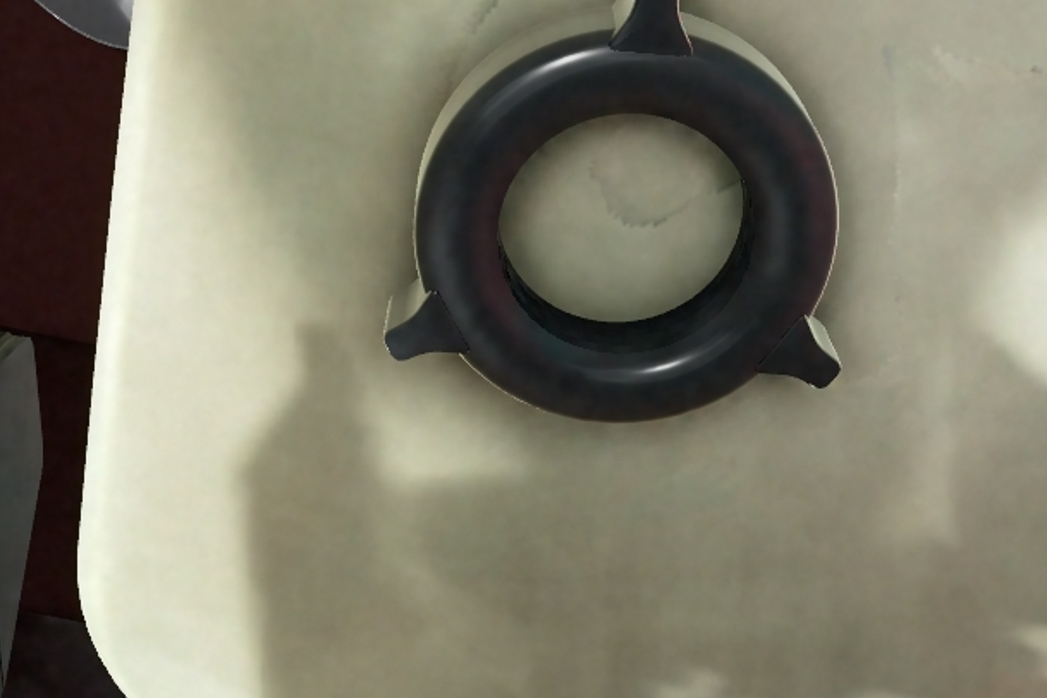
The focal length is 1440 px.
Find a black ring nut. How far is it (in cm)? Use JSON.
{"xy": [789, 205], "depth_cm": 17.9}
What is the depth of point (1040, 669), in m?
0.23
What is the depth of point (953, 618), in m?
0.23
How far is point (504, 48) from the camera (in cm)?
18.0
